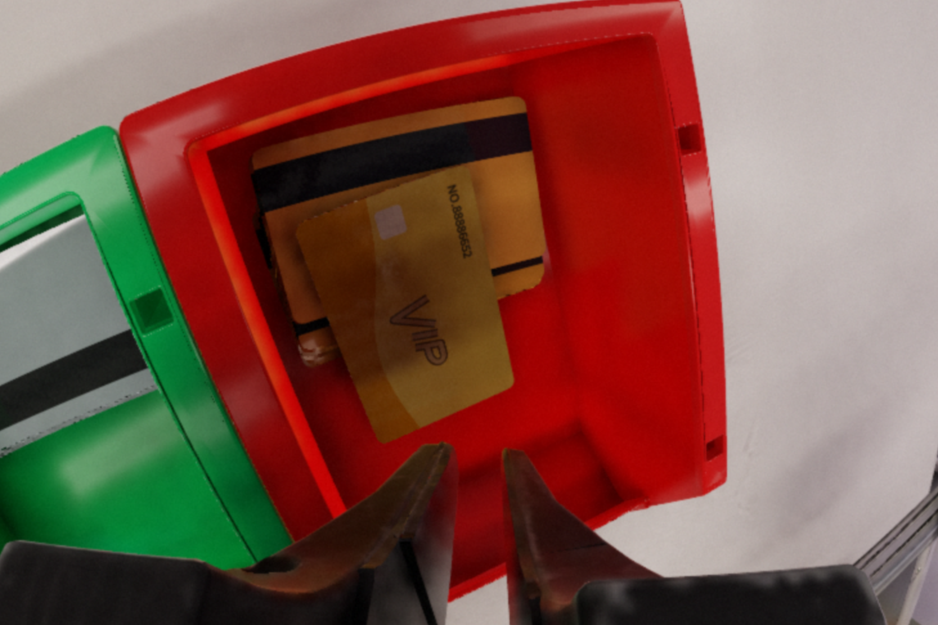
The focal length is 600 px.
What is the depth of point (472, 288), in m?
0.192
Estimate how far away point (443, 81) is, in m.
0.171
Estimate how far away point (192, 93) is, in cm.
8.5
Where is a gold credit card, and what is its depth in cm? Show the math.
Location: (391, 292)
Opposite edges: (334, 335), (492, 276)
Size in pixels = sqrt((492 - 334)^2 + (335 - 276)^2) = 169 px
Actual size ≈ 5.4 cm
Depth = focal length * actual size / size in pixels = 600 * 5.4 / 169 = 19.2 cm
